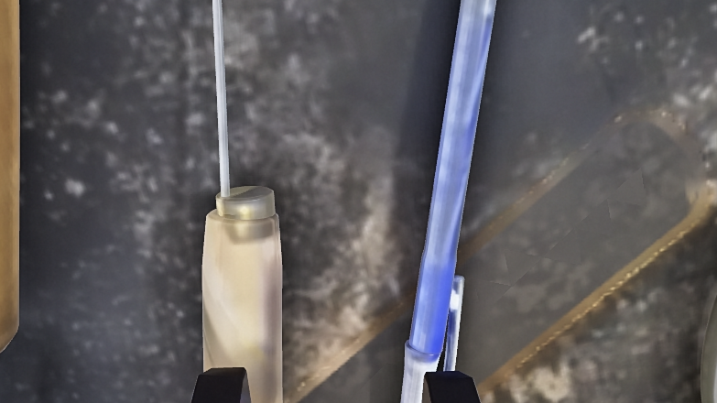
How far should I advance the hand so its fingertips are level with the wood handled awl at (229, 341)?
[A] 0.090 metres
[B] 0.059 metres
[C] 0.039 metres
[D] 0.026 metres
D
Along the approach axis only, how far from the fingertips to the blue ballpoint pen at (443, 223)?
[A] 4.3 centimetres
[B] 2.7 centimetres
A
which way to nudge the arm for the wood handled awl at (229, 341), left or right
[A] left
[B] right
A
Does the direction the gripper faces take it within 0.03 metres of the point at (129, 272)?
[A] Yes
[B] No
B
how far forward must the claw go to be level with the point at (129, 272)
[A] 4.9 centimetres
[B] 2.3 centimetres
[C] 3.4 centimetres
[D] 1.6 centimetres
A
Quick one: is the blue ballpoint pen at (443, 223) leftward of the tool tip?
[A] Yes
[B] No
B
